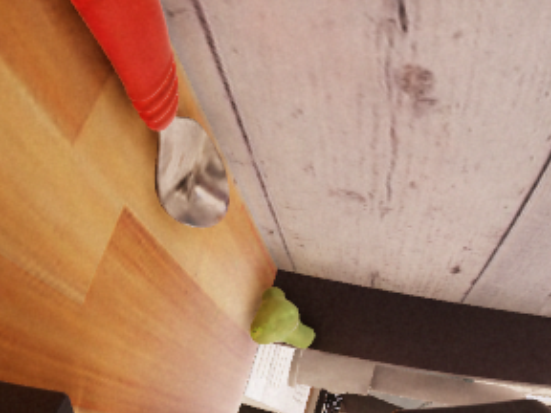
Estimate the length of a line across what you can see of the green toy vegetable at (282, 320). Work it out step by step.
Real span ≈ 2.8 cm
Edges: (280, 342), (285, 294)
Span in pixels = sqrt((285 - 280)^2 + (342 - 294)^2) = 48 px
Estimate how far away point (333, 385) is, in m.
0.417
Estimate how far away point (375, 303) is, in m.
0.294
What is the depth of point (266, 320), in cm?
26.4
